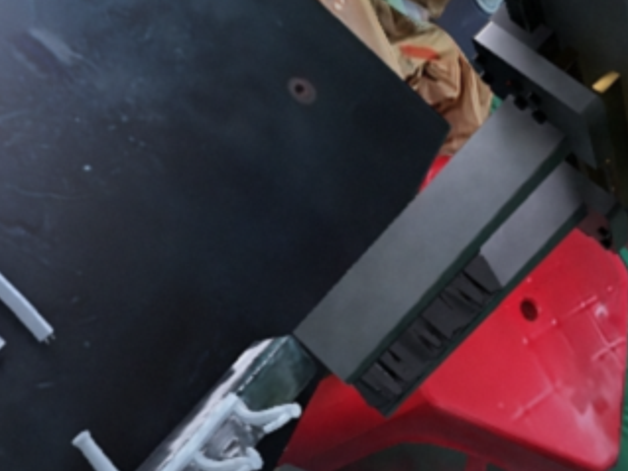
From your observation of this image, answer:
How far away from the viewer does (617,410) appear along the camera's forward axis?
1.011m

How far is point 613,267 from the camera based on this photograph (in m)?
1.105

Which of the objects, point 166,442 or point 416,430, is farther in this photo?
point 416,430

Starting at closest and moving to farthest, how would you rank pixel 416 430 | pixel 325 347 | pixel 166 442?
1. pixel 325 347
2. pixel 166 442
3. pixel 416 430

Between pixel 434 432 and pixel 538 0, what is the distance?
2.388 ft

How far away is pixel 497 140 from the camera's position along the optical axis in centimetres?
26.8

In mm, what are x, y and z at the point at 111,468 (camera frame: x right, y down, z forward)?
(-56, 64, 299)

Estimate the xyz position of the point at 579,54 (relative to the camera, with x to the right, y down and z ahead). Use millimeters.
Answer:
(64, -44, 256)

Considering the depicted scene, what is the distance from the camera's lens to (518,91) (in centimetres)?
25.8

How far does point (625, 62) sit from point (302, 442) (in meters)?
0.796

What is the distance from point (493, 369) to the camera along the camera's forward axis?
948 mm

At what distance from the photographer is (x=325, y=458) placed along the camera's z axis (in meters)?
0.989

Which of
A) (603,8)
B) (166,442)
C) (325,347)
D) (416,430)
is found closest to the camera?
(603,8)

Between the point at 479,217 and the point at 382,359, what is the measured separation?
0.053 metres

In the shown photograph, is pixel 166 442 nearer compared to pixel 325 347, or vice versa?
pixel 325 347

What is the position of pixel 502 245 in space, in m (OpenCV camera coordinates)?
(0.053, 0.003, 0.297)

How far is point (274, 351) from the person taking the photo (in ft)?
1.197

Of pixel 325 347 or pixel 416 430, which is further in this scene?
pixel 416 430

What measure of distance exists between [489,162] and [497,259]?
0.039 metres

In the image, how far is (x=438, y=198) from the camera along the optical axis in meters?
0.268

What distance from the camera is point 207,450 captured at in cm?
33.7

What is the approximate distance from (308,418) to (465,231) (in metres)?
0.745
